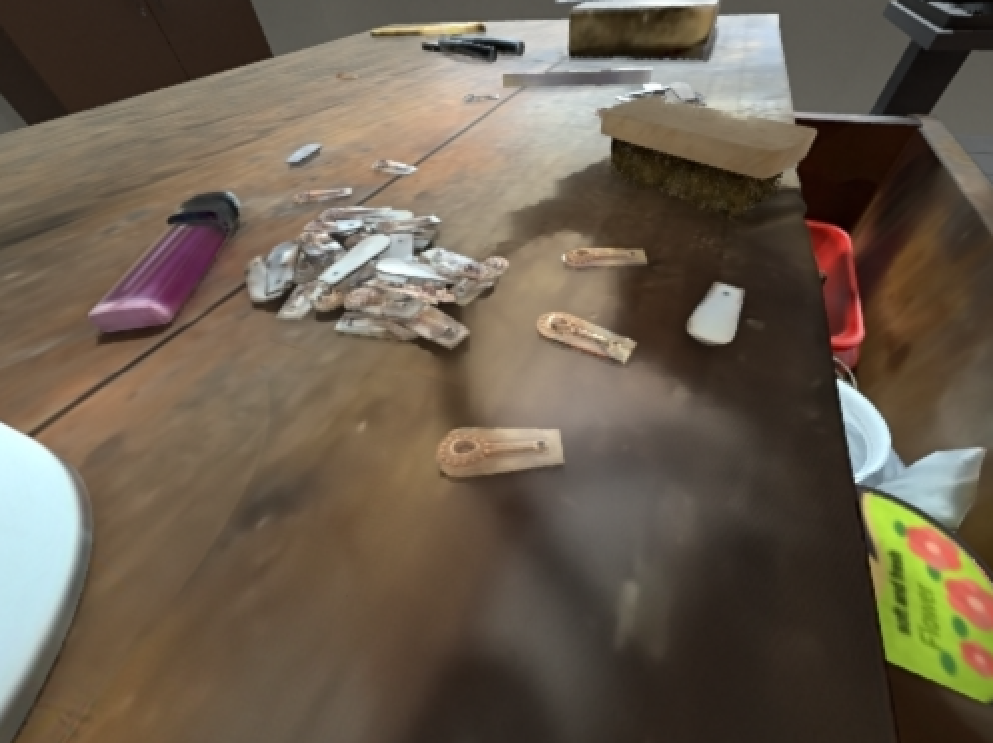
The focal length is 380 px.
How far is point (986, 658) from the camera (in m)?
0.14
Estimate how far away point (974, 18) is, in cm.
31.4
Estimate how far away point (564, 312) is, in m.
0.11
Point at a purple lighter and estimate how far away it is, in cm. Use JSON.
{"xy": [202, 220], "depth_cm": 15.0}
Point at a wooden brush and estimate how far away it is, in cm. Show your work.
Pixel: (676, 132)
Endpoints: (611, 140), (780, 174)
Apparent size = sqrt((780 - 611)^2 + (174 - 140)^2) = 172 px
Actual size ≈ 6.9 cm
Distance = focal length * actual size / apparent size = 380 * 6.9 / 172 = 15.2 cm
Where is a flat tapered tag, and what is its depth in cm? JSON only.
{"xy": [720, 304], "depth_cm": 10.7}
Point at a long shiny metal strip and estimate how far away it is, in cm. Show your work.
Pixel: (550, 76)
Endpoints: (503, 80), (651, 75)
Apparent size = sqrt((651 - 503)^2 + (80 - 75)^2) = 148 px
Actual size ≈ 10.9 cm
Distance = focal length * actual size / apparent size = 380 * 10.9 / 148 = 28.0 cm
